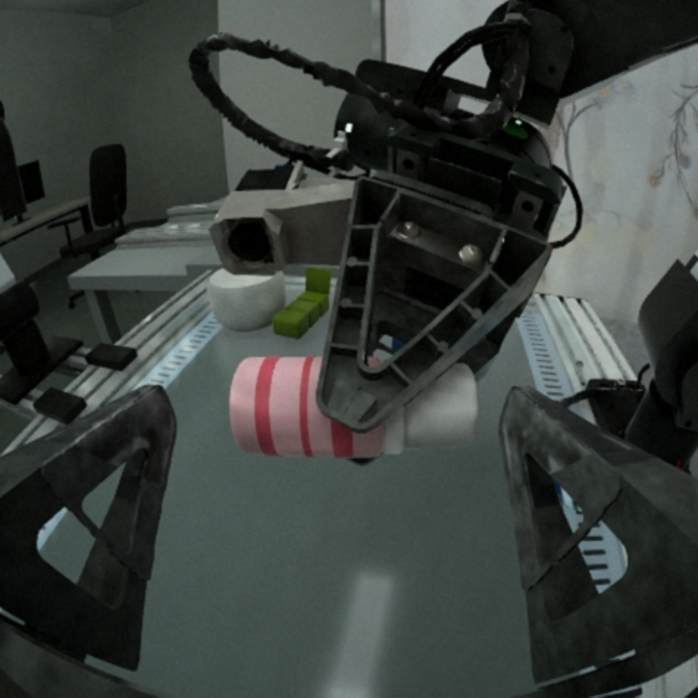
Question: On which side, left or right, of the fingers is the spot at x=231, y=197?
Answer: Left, no doubt.

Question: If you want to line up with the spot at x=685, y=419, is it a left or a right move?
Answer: Right.

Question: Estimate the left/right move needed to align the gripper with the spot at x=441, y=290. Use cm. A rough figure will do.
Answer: About 4 centimetres right, I think.

